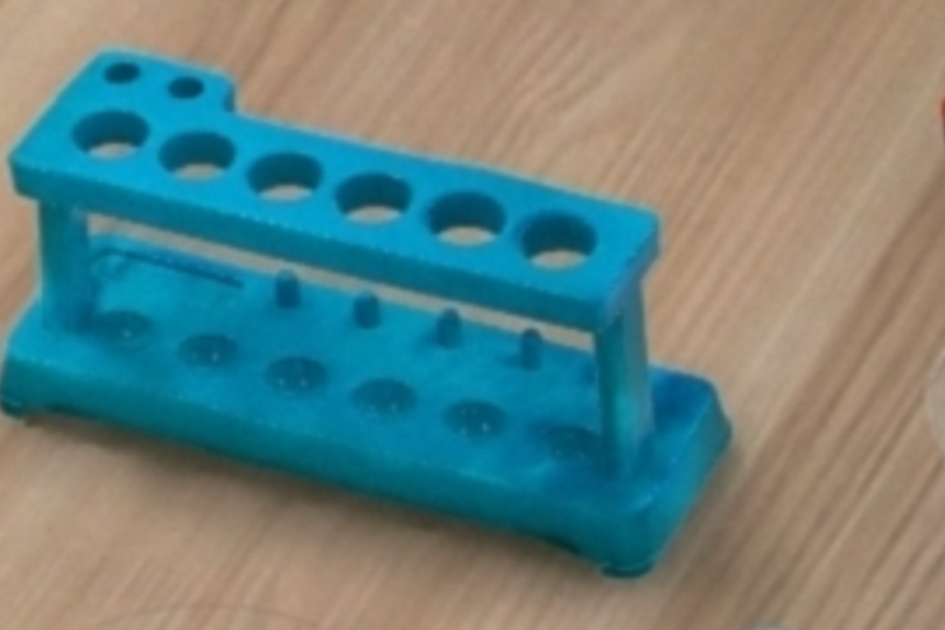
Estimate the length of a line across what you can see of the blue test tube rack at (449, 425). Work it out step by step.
True size ≈ 16.4 cm
Edge pixels: (39, 225), (724, 407)
Apparent size = √((724 − 39)² + (407 − 225)²) = 709 px
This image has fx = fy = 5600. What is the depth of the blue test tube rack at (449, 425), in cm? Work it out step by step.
Depth = focal length × true size / apparent size = 5600 × 16.4 / 709 = 129.5 cm
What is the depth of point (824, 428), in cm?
130.4
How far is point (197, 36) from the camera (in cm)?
144.1
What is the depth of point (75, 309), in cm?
132.0
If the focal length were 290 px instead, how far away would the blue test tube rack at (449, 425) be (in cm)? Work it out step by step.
Depth = focal length × true size / apparent size = 290 × 16.4 / 709 = 6.7 cm
